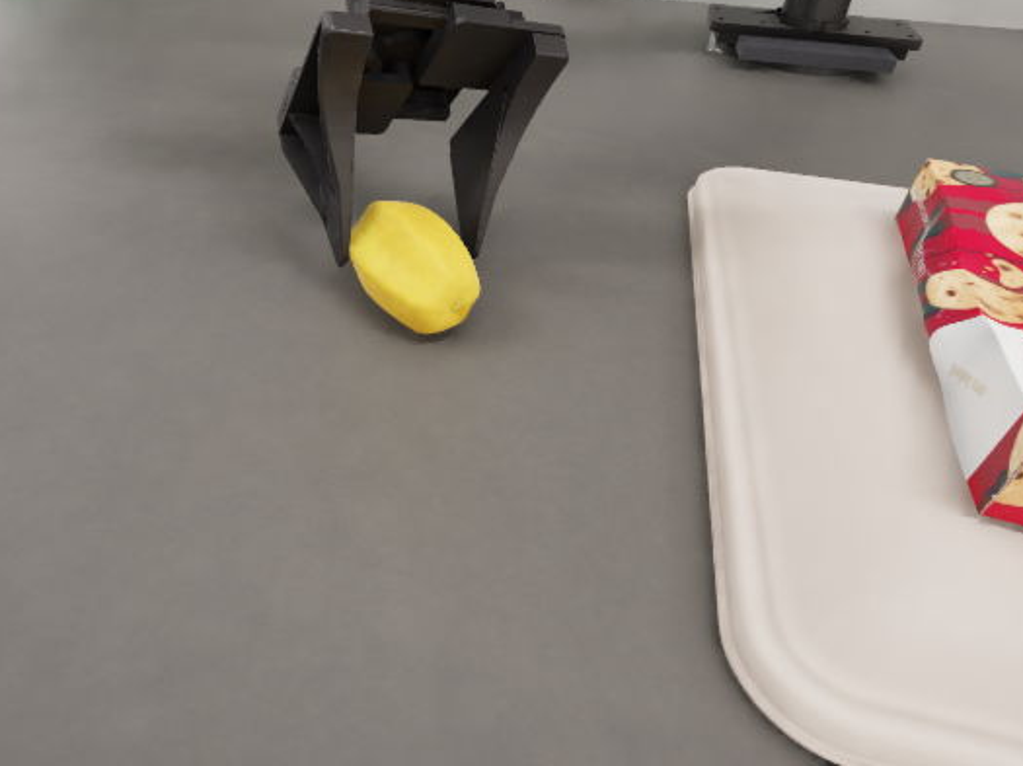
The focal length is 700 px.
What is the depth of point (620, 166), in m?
0.512
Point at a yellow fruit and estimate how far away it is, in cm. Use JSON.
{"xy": [396, 277], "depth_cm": 32.8}
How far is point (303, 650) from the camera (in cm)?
22.1
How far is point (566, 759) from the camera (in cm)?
19.9
